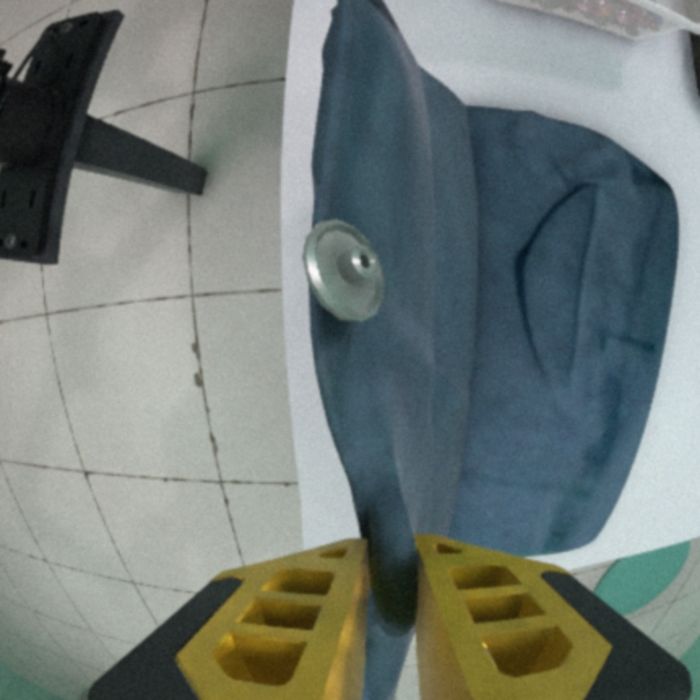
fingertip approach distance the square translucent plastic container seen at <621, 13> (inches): 5.6
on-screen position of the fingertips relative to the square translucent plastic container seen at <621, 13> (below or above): below
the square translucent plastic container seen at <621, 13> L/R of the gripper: right
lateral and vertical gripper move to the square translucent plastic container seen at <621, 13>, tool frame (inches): 6.3 right; 10.5 up
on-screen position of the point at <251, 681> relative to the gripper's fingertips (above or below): below
